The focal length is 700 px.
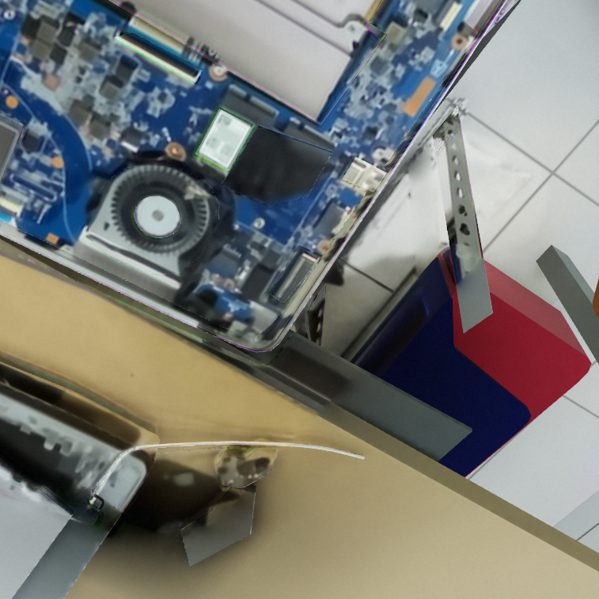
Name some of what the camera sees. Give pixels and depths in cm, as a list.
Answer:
- white wire (301, 445): 36.1 cm

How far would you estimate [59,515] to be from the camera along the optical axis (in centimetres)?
36.1

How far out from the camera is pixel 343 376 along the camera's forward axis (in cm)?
37.4

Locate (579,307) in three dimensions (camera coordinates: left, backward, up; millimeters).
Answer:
(-393, -999, -11)

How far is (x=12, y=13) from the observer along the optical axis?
25.3 centimetres

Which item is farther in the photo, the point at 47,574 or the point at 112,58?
the point at 47,574

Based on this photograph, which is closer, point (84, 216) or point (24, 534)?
point (84, 216)

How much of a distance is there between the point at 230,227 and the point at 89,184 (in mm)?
61

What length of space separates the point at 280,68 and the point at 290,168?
0.039 metres

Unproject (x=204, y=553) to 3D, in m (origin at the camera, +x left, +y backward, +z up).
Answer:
(0.055, -0.405, -0.146)

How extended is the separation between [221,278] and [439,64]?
0.126 meters

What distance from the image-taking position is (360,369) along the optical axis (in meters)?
0.373

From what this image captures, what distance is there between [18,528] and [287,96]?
0.862 feet

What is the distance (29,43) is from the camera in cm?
25.8

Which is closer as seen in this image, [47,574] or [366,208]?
[366,208]

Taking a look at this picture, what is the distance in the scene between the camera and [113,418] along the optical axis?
0.347 meters

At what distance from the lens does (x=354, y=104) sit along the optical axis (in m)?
0.272

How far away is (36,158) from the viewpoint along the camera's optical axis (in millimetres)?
281
